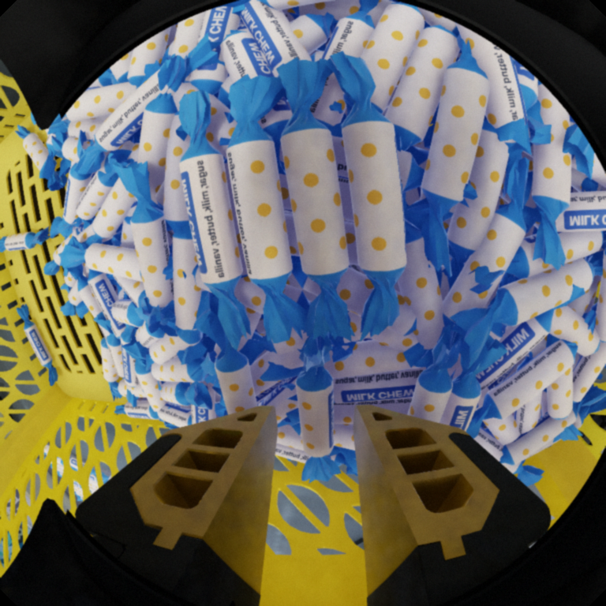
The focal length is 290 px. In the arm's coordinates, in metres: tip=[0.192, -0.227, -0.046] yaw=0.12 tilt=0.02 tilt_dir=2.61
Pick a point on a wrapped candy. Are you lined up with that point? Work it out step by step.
Wrapped candy: at (33, 331)
Going straight down, the gripper lands at: (314, 399)
Offset right in the picture ≈ -0.228 m
Offset up in the picture ≈ -0.003 m
Picture right, in the arm's axes = (cos(yaw), sin(yaw)) = (cos(0.12), sin(0.12)) = (0.993, 0.120)
Picture up, in the arm's axes = (-sin(yaw), cos(yaw)) = (-0.120, 0.993)
Move = offset right × picture right + offset up × picture up = -0.228 × (0.993, 0.120) + (-0.003) × (-0.120, 0.993) = (-0.226, -0.030) m
Target = tip + move = (0.192, -0.227) + (-0.226, -0.030) = (-0.034, -0.257) m
Length of the move = √((-0.226)² + (-0.030)²) = 0.228 m
Lined up (within 0.02 m)? 0.228 ≥ 0.02, so no
